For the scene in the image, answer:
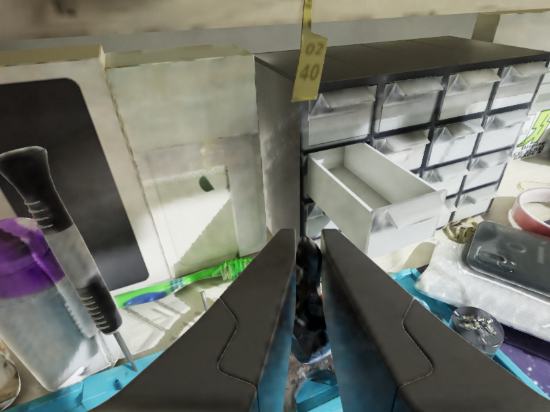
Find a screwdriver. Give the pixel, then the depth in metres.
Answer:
[86,282], 0.156 metres

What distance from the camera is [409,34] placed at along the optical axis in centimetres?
40.5

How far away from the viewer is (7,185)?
19.1cm

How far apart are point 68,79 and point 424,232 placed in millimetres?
204

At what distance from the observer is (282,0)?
79 mm

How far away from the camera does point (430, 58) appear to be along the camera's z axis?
8.97 inches

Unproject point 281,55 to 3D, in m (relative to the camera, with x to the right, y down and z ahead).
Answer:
(0.006, -0.114, 0.248)

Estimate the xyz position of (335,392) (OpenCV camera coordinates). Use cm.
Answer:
(3.5, 10.6, 18.4)

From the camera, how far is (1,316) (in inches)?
6.11

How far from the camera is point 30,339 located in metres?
0.165

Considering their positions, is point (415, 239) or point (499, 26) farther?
point (499, 26)

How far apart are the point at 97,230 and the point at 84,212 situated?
1.5 centimetres

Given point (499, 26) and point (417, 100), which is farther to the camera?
point (499, 26)

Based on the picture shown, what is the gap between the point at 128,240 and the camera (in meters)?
0.237

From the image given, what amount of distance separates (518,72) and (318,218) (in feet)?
0.577

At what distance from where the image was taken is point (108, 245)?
234 mm

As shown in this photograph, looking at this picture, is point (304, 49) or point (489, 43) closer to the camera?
point (304, 49)

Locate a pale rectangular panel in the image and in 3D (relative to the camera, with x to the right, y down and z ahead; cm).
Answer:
(176, 127), at (-6.1, -4.9, 20.8)

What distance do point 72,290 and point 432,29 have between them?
0.477 m
